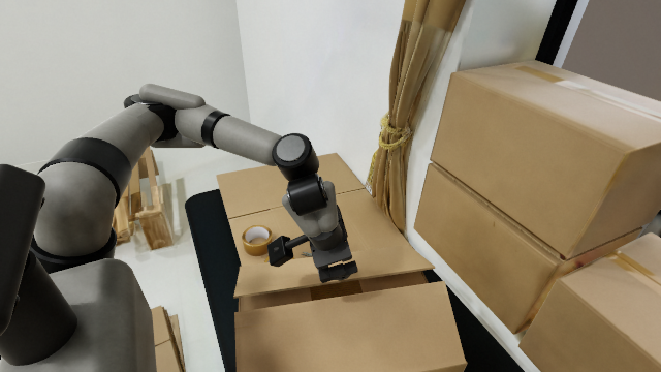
Measured point to point, pixel (562, 99) and the closed cardboard box seen at (507, 144) are 14 centimetres apart.
The depth of the closed cardboard box seen at (507, 144) is 75 centimetres.
Between pixel (492, 161) and pixel (28, 311), the one closer to the camera is pixel (28, 311).
The camera sees pixel (562, 99) at a depth of 73 centimetres.
Checking pixel (590, 233) against pixel (377, 255), the farther from the camera turns out to be pixel (377, 255).
